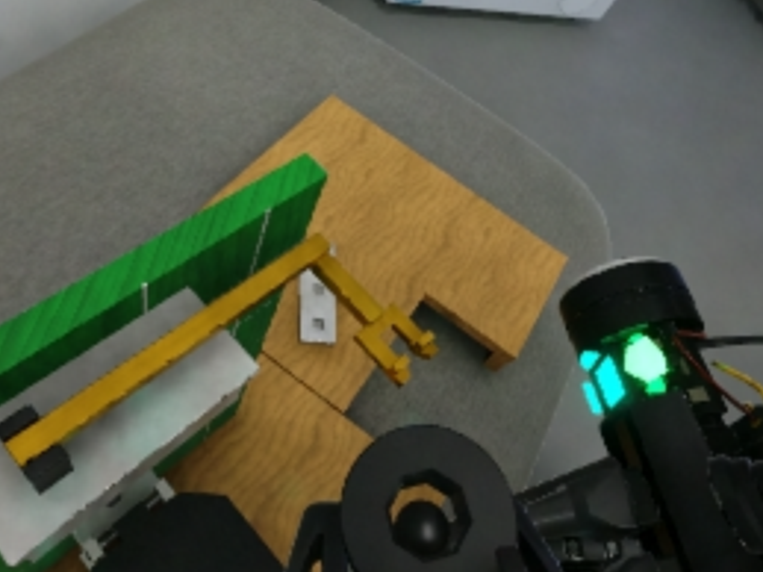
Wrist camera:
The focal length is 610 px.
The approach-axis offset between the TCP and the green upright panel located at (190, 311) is 8 cm.
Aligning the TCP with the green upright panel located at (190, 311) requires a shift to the left.
